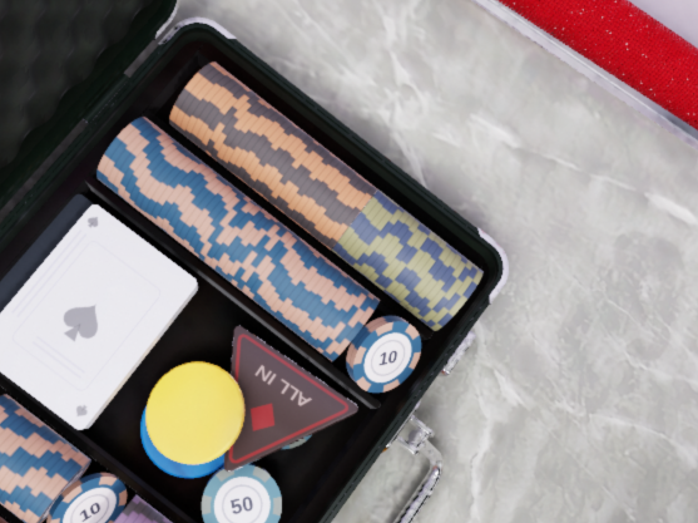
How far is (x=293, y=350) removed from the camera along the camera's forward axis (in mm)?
394

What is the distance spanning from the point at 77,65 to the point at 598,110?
0.29 metres

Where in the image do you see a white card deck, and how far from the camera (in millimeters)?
(104, 270), 360 millimeters

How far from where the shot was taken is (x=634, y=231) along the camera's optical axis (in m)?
0.44

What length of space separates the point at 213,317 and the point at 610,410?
0.724 ft

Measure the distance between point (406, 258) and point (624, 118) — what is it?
174mm

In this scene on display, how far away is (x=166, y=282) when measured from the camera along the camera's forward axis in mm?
364

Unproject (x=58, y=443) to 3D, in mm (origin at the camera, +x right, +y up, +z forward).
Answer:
(-133, -83, 342)

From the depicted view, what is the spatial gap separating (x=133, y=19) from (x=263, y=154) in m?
0.09

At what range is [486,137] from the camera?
43.8 cm

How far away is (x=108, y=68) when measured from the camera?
36.7cm

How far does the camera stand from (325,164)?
0.38m

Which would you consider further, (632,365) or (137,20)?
(632,365)

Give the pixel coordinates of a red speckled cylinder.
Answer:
(620,24)

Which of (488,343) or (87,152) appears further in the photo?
(488,343)

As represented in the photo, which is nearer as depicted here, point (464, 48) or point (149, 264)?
point (149, 264)

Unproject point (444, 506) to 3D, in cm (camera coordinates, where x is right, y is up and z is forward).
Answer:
(5.0, -12.8, 39.7)

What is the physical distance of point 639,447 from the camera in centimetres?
41.9

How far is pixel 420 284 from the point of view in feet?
1.23
